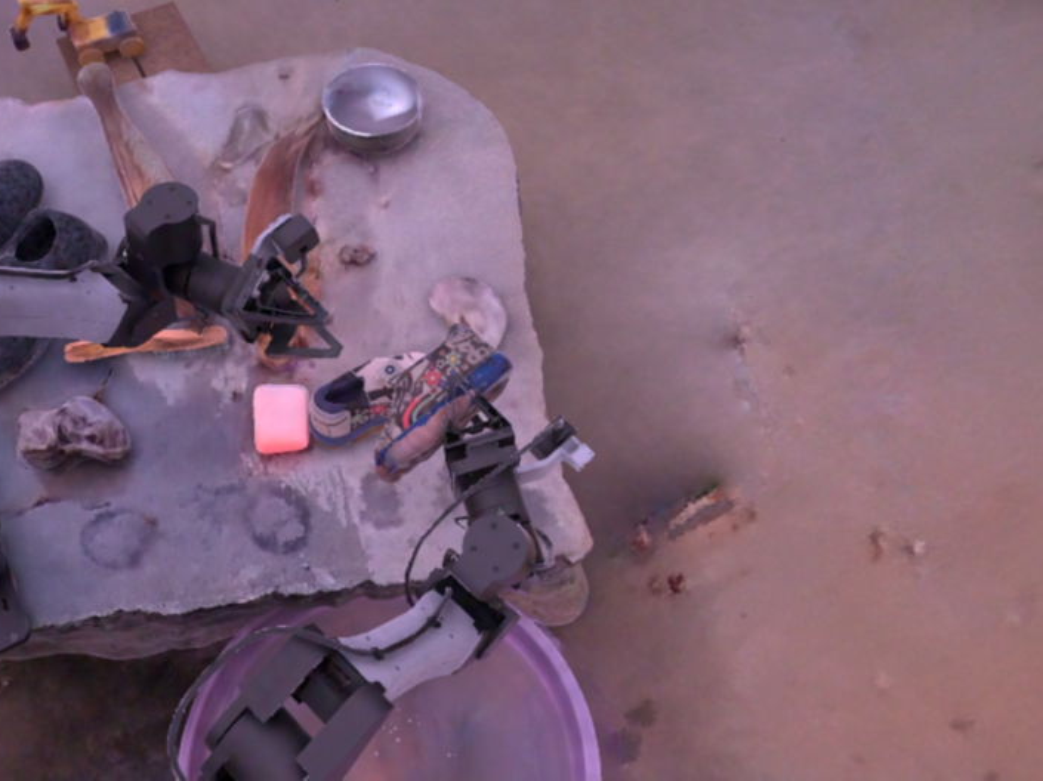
The small metal bowl at (373, 99) is roughly 0.14 metres across.
The real-world distance between the small metal bowl at (373, 99) and the pink soap bar at (271, 426) is approximately 0.56 metres.
The toy excavator at (117, 28) appears at a camera distance of 1.81 metres.
